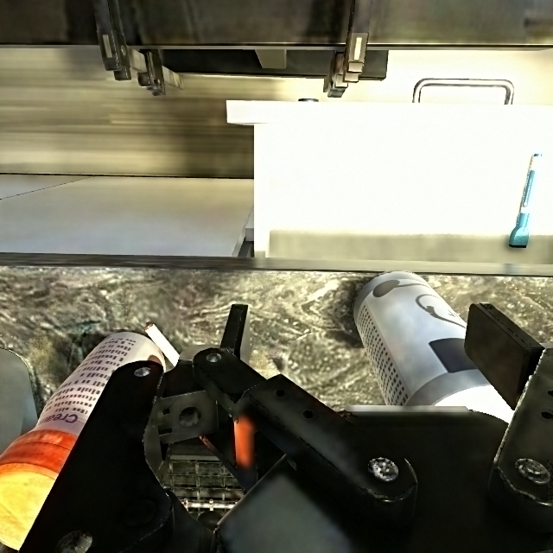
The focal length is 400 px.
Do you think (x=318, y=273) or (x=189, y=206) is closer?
(x=318, y=273)

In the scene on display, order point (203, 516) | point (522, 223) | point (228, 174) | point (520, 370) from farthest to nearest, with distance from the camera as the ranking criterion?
point (228, 174) > point (522, 223) > point (203, 516) > point (520, 370)

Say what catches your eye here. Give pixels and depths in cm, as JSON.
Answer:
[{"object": "marker", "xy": [530, 188], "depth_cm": 50.4}]

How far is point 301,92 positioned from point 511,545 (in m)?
1.148

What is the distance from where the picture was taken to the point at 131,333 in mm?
382

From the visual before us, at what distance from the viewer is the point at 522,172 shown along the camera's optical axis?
1.667ft

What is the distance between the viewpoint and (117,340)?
1.200 ft

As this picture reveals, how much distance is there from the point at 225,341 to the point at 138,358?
258 millimetres

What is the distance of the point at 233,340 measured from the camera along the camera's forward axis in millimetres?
125

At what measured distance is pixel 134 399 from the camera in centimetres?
9.4

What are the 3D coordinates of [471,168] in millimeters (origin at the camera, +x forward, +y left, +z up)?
(508, -250, 139)

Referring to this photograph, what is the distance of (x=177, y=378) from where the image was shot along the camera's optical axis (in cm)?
11.2

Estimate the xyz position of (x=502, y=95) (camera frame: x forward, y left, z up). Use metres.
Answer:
(1.063, -0.608, 0.487)

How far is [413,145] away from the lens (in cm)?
50.0

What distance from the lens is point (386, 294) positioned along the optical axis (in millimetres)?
323

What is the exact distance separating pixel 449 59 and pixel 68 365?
3.718 feet

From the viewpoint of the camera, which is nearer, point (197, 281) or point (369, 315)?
point (369, 315)
